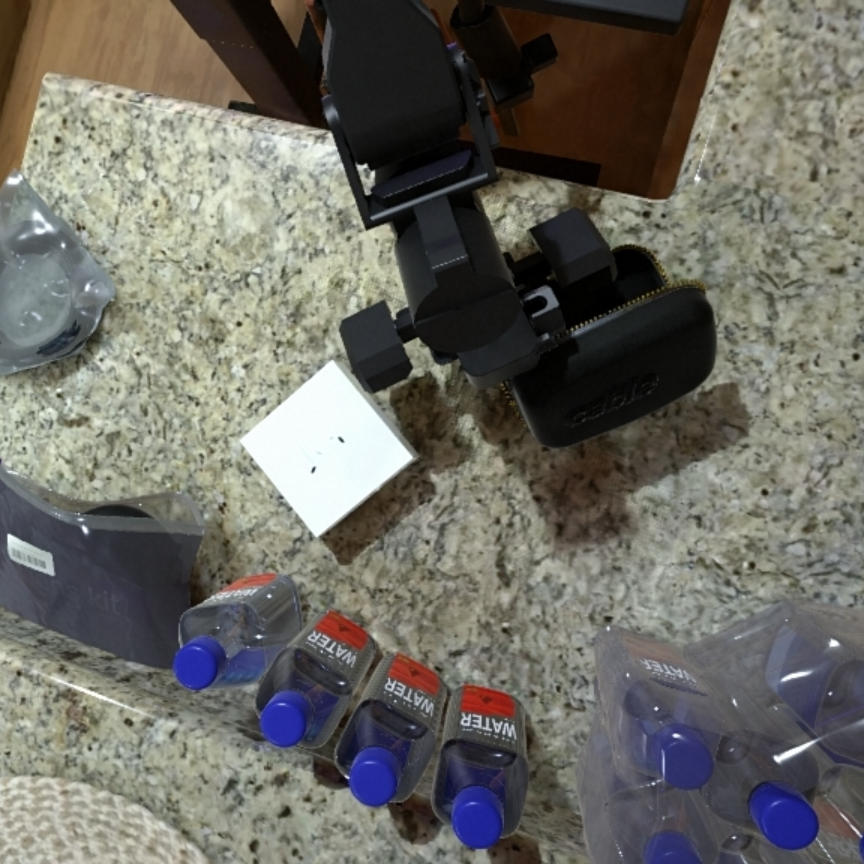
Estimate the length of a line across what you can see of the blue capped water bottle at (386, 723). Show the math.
Actual size: about 5.8 cm
Edges: (356, 708), (435, 748)
Size in pixels = sqrt((435 - 356)^2 + (748 - 708)^2) = 89 px
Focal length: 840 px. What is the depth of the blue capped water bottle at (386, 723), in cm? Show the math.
Depth = focal length * actual size / size in pixels = 840 * 5.8 / 89 = 54.7 cm
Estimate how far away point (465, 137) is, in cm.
151.2
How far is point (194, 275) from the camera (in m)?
0.728
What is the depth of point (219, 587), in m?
0.726
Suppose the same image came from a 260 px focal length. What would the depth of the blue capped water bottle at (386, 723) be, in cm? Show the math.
Depth = focal length * actual size / size in pixels = 260 * 5.8 / 89 = 16.9 cm
